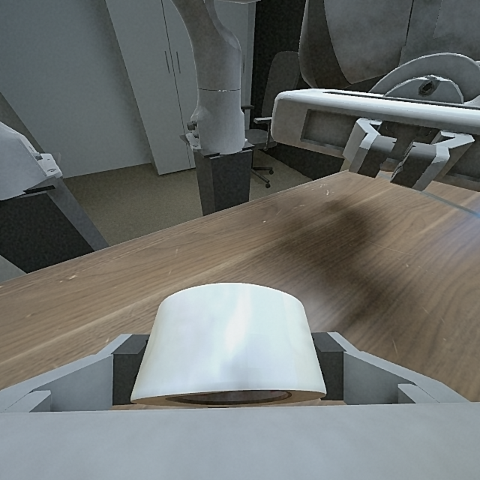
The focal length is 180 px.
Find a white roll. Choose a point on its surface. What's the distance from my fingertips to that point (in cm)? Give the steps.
Where the fingertips would meet: at (231, 347), depth ≈ 8.3 cm
White roll: at (239, 325), depth ≈ 5.2 cm
Forward = object depth − fingertip depth = 5.2 − 8.3 = -3.1 cm
Right of the fingertips ≈ 0.4 cm
Down from the fingertips ≈ -2.5 cm
Straight-line distance = √(forward² + right² + down²) = √((-3.1)² + 0.4² + (-2.5)²) = 4.0 cm
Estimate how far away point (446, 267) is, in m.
0.25
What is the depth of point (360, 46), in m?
0.19
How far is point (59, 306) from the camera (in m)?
0.20
